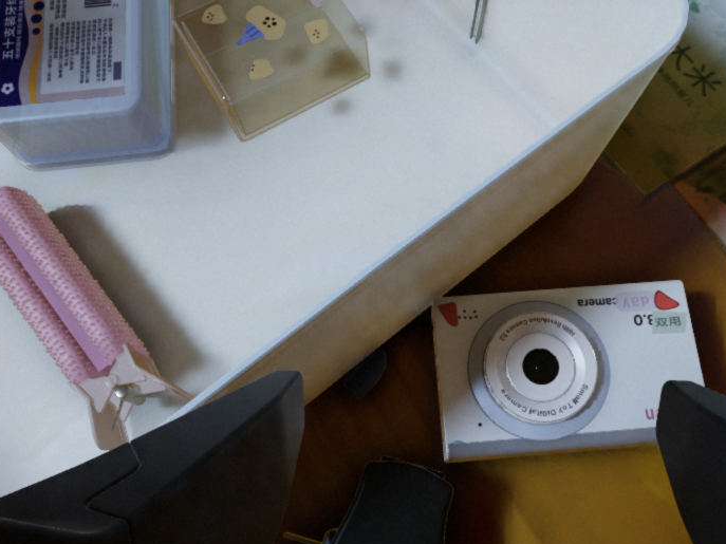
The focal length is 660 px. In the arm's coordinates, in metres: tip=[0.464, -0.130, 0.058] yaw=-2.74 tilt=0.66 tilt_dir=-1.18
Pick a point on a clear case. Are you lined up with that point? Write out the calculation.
Clear case: at (254, 55)
Spot straight below the gripper: (448, 464)
Error right in the picture ≈ -0.077 m
Error up in the picture ≈ 0.146 m
Picture right, in the arm's axes = (cos(yaw), sin(yaw)) = (cos(-2.74), sin(-2.74)) = (-0.920, -0.391)
Picture up, in the arm's axes = (-sin(yaw), cos(yaw)) = (0.391, -0.920)
Move = error right × picture right + error up × picture up = -0.077 × (-0.920, -0.391) + 0.146 × (0.391, -0.920) = (0.128, -0.104) m
New position = tip + move = (0.464, -0.130) + (0.128, -0.104) = (0.592, -0.234) m
Distance to move = √(0.128² + (-0.104)²) = 0.165 m
Lined up (within 0.02 m)? 0.165 ≥ 0.02, so no
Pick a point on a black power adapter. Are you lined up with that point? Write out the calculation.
Black power adapter: at (402, 519)
Spot straight below the gripper: (448, 464)
Error right in the picture ≈ -0.015 m
Error up in the picture ≈ -0.018 m
Picture right, in the arm's axes = (cos(yaw), sin(yaw)) = (cos(-2.74), sin(-2.74)) = (-0.920, -0.391)
Picture up, in the arm's axes = (-sin(yaw), cos(yaw)) = (0.391, -0.920)
Move = error right × picture right + error up × picture up = -0.015 × (-0.920, -0.391) + (-0.018) × (0.391, -0.920) = (0.007, 0.022) m
New position = tip + move = (0.464, -0.130) + (0.007, 0.022) = (0.471, -0.108) m
Distance to move = √(0.007² + 0.022²) = 0.023 m
Lined up (within 0.02 m)? 0.023 ≥ 0.02, so no
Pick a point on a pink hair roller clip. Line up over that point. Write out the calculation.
Pink hair roller clip: at (34, 267)
Spot straight below the gripper: (448, 464)
Error right in the picture ≈ -0.146 m
Error up in the picture ≈ 0.061 m
Picture right, in the arm's axes = (cos(yaw), sin(yaw)) = (cos(-2.74), sin(-2.74)) = (-0.920, -0.391)
Picture up, in the arm's axes = (-sin(yaw), cos(yaw)) = (0.391, -0.920)
Move = error right × picture right + error up × picture up = -0.146 × (-0.920, -0.391) + 0.061 × (0.391, -0.920) = (0.158, 0.001) m
New position = tip + move = (0.464, -0.130) + (0.158, 0.001) = (0.622, -0.129) m
Distance to move = √(0.158² + 0.001²) = 0.158 m
Lined up already (within 0.02 m)? 0.158 ≥ 0.02, so no
